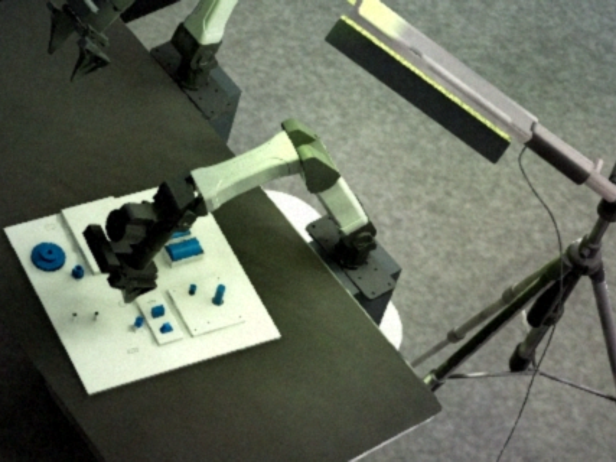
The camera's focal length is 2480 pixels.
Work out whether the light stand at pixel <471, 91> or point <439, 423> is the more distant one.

Point <439, 423>

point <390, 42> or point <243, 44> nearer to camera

Point <390, 42>

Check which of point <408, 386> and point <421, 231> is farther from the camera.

Point <421, 231>

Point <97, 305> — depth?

14.6 ft

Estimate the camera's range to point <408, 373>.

14.8 ft

